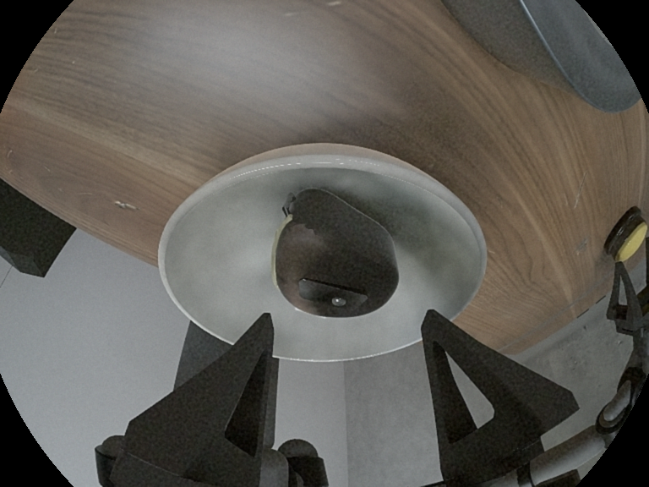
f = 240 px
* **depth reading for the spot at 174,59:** 7.2 centimeters
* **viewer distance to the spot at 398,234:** 13.1 centimeters
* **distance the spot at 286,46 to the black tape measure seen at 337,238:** 8.5 centimeters
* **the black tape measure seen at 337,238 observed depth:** 9.7 centimeters
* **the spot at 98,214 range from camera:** 13.3 centimeters
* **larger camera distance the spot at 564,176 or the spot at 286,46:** the spot at 564,176
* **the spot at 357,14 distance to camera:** 6.5 centimeters
